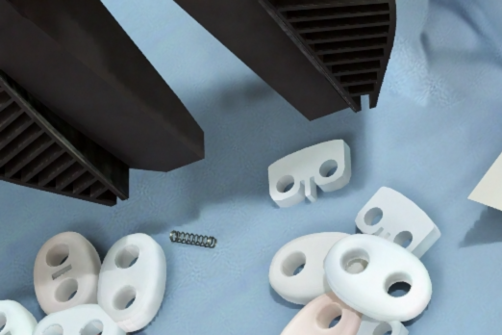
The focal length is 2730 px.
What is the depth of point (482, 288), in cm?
53.7
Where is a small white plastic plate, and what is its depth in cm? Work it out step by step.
Position in the image: (282, 172)
Endpoints: (269, 188), (350, 162)
Apparent span = sqrt((350 - 269)**2 + (188 - 162)**2) = 85 px
True span ~ 1.8 cm
Distance from the camera = focal length * true span / apparent span = 2730 * 1.8 / 85 = 57.8 cm
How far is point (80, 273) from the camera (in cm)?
58.2
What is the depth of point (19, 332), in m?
0.58
